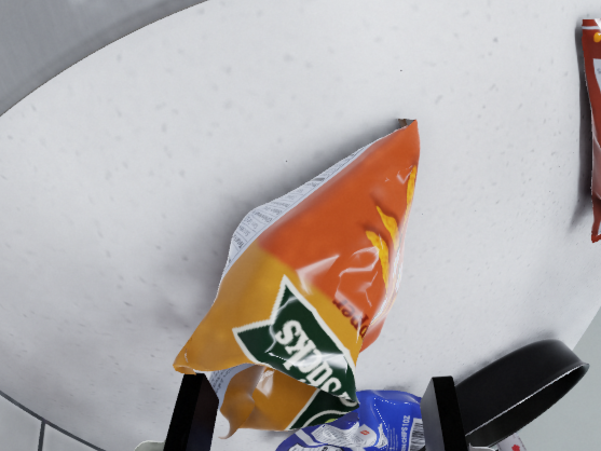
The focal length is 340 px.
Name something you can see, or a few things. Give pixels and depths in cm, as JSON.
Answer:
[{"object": "orange snack bag", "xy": [296, 324], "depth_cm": 8.5}, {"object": "black frying pan", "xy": [497, 397], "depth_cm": 26.3}]

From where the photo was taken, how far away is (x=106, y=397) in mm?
199

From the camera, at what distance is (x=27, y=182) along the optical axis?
0.348 ft

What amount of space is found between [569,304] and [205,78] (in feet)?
1.298

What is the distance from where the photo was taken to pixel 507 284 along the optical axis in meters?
0.218

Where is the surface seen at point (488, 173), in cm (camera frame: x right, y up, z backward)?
(9.3, 2.7, -15.2)

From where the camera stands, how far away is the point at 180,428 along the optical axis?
0.085 metres

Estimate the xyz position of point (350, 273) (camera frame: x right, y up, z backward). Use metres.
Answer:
(0.014, -0.013, -0.092)

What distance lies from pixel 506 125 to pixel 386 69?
2.78 inches

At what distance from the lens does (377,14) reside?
0.329ft

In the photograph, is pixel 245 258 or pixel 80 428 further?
pixel 80 428

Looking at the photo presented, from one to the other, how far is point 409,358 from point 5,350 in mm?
295

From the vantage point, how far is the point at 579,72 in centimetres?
12.4

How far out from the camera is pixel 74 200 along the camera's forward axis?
116 millimetres

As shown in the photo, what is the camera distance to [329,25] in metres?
0.101

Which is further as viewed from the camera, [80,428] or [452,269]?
[80,428]

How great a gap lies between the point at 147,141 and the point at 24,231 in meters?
0.074

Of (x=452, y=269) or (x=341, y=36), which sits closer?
(x=341, y=36)
